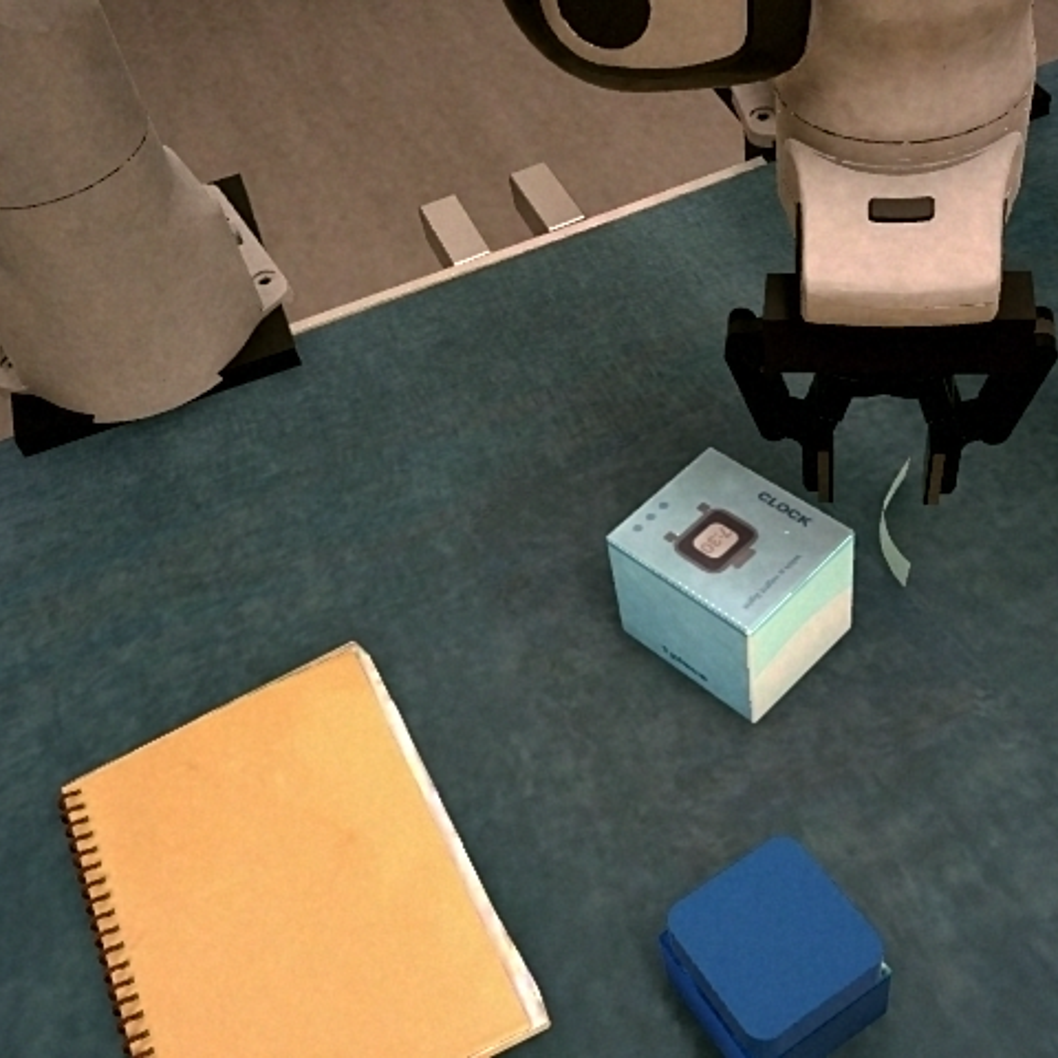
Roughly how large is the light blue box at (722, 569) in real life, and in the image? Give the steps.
Physical size: about 10.8 cm
Edges: (639, 509), (830, 646)
Apparent size = sqrt((830 - 639)^2 + (646 - 509)^2) = 235 px
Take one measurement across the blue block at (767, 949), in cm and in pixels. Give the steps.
Physical size: about 7.7 cm
Edges: (714, 875), (838, 1046)
Apparent size = sqrt((838 - 714)^2 + (1046 - 875)^2) = 211 px
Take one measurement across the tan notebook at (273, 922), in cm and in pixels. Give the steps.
Physical size: about 15.3 cm
Edges: (117, 1001), (455, 831)
Apparent size = sqrt((455 - 117)^2 + (1001 - 831)^2) = 378 px
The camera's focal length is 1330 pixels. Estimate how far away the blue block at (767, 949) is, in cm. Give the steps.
Depth = focal length * physical size / apparent size = 1330 * 7.7 / 211 = 48.5 cm
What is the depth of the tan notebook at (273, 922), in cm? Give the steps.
Depth = focal length * physical size / apparent size = 1330 * 15.3 / 378 = 53.8 cm
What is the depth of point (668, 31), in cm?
41.8
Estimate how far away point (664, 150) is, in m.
2.172
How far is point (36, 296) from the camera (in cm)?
72.7
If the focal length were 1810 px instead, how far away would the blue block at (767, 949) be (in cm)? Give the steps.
Depth = focal length * physical size / apparent size = 1810 * 7.7 / 211 = 66.1 cm
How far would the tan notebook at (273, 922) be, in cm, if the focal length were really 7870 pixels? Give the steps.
Depth = focal length * physical size / apparent size = 7870 * 15.3 / 378 = 318.5 cm
